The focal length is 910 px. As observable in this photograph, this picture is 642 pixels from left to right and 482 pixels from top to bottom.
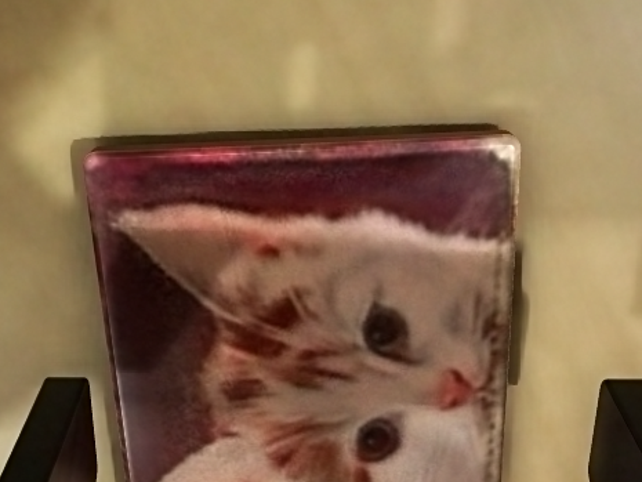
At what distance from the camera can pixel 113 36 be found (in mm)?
152

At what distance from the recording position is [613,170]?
0.165 meters

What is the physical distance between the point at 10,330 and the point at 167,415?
35mm

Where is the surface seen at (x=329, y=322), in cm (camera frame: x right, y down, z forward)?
(0.1, 1.5, 16.7)

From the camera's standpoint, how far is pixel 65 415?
0.141 m

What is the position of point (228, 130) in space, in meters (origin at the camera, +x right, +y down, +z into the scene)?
(-0.016, -0.020, 0.160)

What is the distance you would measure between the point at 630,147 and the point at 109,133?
9.3cm

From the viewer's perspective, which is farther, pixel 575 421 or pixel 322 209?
pixel 575 421

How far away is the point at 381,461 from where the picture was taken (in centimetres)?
18.1

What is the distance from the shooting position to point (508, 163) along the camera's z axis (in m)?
0.157

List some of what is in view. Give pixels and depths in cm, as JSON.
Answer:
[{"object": "cat picture slab", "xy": [373, 341], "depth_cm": 16.9}]

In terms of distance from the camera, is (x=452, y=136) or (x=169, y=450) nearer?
(x=452, y=136)

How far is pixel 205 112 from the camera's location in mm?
158

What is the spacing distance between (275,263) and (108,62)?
45 mm

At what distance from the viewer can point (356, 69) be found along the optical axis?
0.156 meters

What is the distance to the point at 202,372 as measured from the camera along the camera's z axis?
170 mm

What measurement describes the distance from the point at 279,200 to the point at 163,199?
0.020 m
